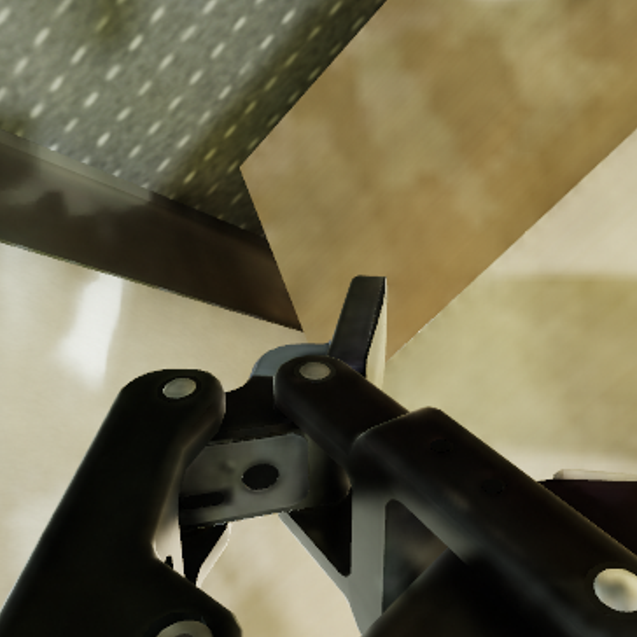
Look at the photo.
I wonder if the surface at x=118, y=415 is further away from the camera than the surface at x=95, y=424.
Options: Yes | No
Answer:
No
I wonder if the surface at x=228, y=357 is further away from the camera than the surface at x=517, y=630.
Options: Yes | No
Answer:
Yes
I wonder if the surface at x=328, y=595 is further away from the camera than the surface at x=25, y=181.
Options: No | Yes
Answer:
No
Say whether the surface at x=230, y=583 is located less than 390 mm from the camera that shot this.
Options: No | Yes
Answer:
Yes
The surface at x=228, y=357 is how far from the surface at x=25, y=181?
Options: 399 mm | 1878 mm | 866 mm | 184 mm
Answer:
184 mm
